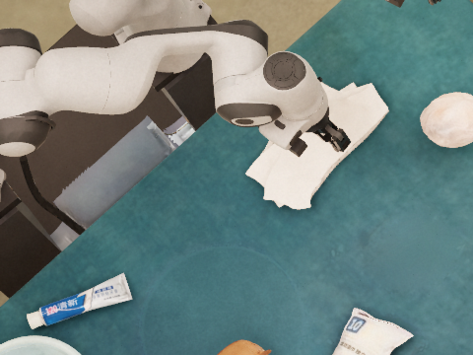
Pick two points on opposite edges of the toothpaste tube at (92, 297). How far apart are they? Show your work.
Real size ≈ 17.1 cm
Edges: (39, 315), (127, 286)
Apparent size = √((127 - 39)² + (315 - 286)²) = 93 px
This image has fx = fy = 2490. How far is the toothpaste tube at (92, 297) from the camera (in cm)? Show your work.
Distance = focal length × real size / apparent size = 2490 × 17.1 / 93 = 457.8 cm
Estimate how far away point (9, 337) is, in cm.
462.9
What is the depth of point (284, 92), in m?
4.174
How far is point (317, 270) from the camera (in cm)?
455.3
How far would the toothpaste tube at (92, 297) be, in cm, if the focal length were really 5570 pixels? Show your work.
Distance = focal length × real size / apparent size = 5570 × 17.1 / 93 = 1024.2 cm
